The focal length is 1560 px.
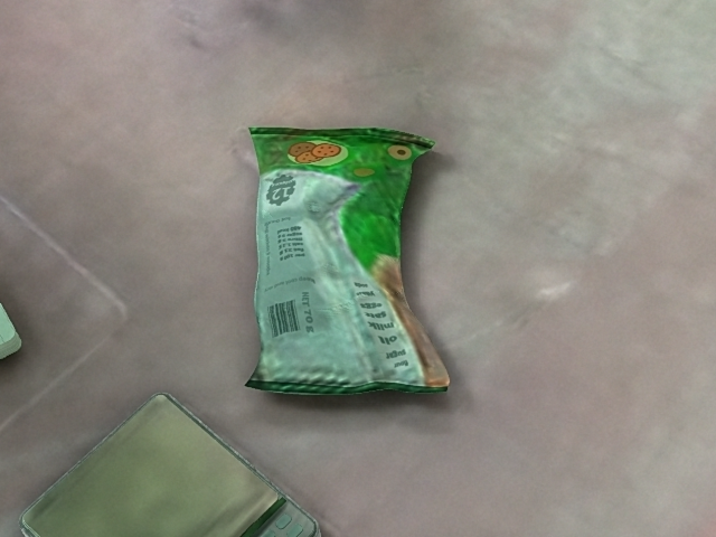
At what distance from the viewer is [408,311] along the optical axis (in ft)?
2.93

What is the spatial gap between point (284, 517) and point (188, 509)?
52 mm

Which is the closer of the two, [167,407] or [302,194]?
[167,407]

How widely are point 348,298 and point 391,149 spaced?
11.4 cm

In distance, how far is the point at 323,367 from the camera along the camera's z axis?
34.23 inches

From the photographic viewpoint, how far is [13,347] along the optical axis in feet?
2.97

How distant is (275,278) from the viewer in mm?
894

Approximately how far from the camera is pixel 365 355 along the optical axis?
874 millimetres

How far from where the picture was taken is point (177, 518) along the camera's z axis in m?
0.83

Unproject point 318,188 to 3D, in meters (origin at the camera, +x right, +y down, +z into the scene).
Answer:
(-0.024, -0.048, 0.926)

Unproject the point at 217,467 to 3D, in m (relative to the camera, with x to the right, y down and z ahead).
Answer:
(-0.076, 0.108, 0.844)

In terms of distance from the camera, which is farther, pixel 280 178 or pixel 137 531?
pixel 280 178

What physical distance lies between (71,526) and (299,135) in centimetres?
28.5

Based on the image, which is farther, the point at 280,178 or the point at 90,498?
the point at 280,178

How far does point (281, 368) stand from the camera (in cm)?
87.3

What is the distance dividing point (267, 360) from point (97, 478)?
0.11m

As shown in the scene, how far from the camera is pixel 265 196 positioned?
932mm

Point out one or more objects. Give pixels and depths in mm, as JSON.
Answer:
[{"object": "green snack bag", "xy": [311, 339], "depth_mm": 875}]
